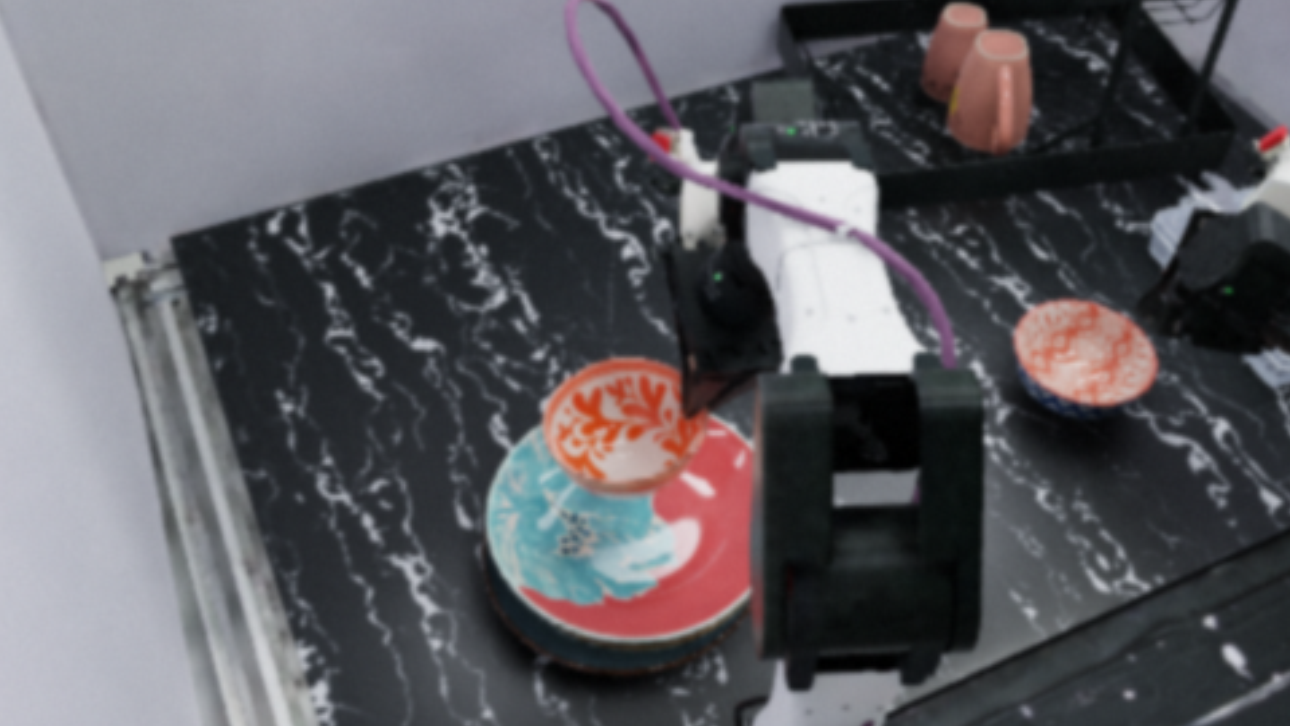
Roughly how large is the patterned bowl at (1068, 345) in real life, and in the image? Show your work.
True span ~ 11.4 cm
Edges: (1015, 360), (1154, 360)
Span in pixels = 1154 - 1015 = 139 px
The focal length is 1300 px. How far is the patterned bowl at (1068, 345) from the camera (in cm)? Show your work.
Distance from the camera = focal length * true span / span in pixels = 1300 * 11.4 / 139 = 106.6 cm
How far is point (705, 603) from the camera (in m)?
0.92
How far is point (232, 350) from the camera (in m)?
1.13
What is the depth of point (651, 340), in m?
1.16
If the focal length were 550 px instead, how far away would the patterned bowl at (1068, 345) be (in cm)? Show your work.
Distance from the camera = focal length * true span / span in pixels = 550 * 11.4 / 139 = 45.1 cm
